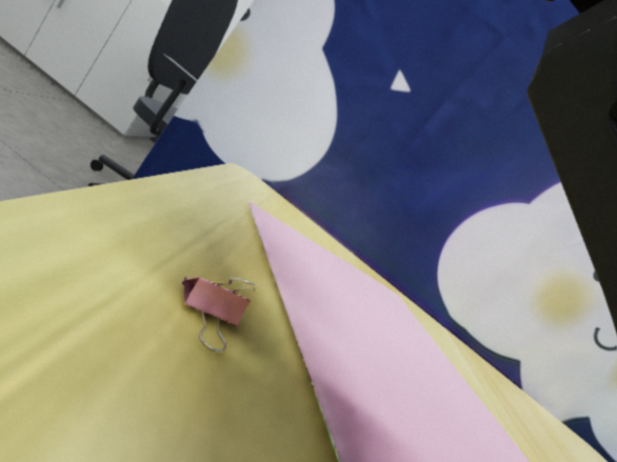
(1) Along the viewing direction, how far away is the pink binder clip @ (199,288)?
A) 0.15 meters B) 0.48 meters C) 0.27 meters
Solution: A
(2) What is the distance between the camera and the spot at (517,283)?
A) 0.89 meters B) 3.22 meters C) 1.69 meters D) 0.47 meters
Solution: D
(3) Estimate depth: the spot at (313,284).
A) 0.39 meters B) 0.26 meters
Solution: B
(4) The spot at (201,13) farther than the spot at (11,426) by?
A) 1.52 meters B) 0.90 meters
Solution: A
(5) what depth is the spot at (252,49) at
A) 0.27 meters B) 0.43 meters C) 0.70 meters D) 0.17 meters
Solution: B
